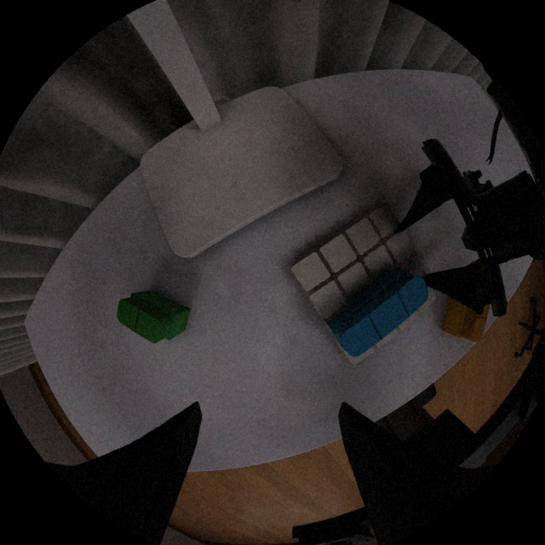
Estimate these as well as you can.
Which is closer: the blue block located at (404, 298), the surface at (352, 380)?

blue block located at (404, 298)

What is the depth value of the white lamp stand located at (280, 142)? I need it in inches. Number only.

7.5

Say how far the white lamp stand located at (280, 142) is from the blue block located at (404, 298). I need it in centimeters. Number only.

19.8

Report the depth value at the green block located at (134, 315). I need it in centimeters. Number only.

16.4

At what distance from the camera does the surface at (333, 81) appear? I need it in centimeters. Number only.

20.1

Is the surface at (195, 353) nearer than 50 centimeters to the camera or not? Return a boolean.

True

